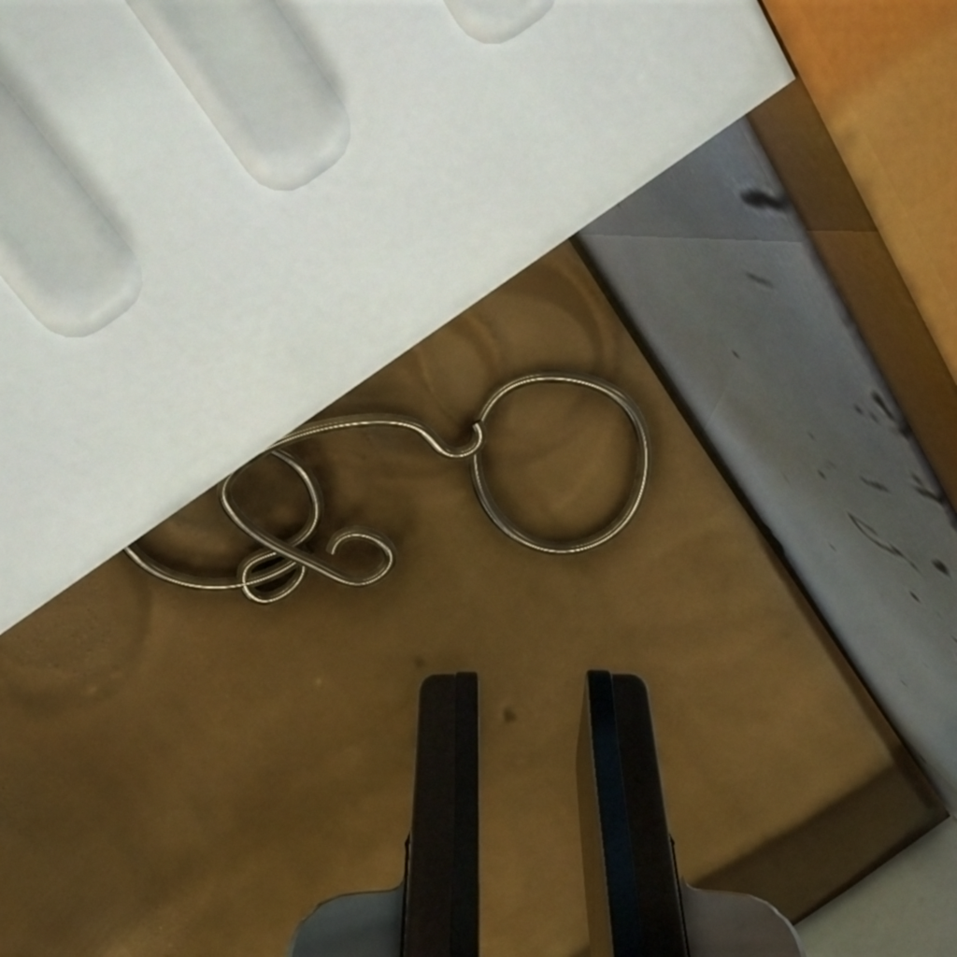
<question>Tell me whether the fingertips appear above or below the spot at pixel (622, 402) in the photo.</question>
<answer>Below</answer>
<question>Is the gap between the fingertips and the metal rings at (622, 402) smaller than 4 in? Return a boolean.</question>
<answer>True</answer>
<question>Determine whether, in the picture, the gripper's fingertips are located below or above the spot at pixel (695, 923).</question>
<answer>Above</answer>
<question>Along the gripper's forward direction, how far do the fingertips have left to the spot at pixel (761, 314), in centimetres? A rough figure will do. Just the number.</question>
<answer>2</answer>
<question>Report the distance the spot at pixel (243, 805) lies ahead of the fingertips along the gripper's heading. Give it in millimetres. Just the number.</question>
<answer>24</answer>
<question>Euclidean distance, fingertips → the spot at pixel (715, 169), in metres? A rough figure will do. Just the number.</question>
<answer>0.07</answer>
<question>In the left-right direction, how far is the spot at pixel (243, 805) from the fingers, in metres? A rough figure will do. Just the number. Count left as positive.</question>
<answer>+0.05</answer>
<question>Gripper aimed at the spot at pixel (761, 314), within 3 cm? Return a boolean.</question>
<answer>False</answer>
